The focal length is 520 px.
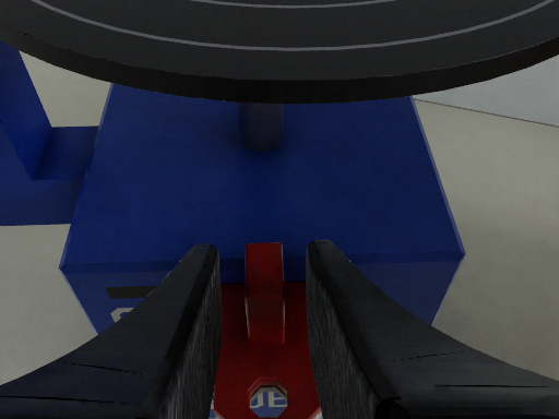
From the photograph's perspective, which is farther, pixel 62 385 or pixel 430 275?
pixel 430 275

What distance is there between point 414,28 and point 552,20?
2.2 centimetres

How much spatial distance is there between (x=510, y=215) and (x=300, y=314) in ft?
0.689

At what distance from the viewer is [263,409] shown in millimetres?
219

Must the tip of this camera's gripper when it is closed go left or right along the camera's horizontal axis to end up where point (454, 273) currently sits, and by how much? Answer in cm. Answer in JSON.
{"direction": "right", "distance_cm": 5.2}

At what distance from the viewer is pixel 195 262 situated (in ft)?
0.333

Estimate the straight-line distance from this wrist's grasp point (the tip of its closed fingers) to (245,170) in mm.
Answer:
47

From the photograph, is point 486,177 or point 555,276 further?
point 486,177

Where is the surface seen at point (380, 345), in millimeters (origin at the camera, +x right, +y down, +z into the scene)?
(13, 18, 69)

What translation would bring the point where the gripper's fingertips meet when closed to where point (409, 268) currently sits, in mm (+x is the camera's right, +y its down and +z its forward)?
(39, 1, 21)

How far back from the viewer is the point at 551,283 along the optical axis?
27.2cm

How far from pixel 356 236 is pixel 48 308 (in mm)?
188

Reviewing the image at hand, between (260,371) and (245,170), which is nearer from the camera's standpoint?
(260,371)

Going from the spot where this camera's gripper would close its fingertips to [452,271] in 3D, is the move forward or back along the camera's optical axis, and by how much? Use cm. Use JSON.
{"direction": "forward", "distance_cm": 2.2}

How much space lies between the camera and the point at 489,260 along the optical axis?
282 millimetres

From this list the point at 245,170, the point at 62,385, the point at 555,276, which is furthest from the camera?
the point at 555,276

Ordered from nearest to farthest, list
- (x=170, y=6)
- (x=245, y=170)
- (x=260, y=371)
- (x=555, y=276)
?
(x=170, y=6) → (x=260, y=371) → (x=245, y=170) → (x=555, y=276)

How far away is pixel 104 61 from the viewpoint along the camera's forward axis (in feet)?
0.238

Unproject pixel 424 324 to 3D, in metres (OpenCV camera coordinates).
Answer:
(0.021, 0.017, 0.076)

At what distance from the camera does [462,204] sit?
12.13 inches

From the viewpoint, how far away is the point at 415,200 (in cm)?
15.2

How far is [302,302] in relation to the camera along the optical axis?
0.462 feet

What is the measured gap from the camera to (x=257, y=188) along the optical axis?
15.5 centimetres

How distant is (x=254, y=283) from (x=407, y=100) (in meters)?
0.099

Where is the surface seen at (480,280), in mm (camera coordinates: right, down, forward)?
(106, 38, 273)

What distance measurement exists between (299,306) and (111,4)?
8.8cm
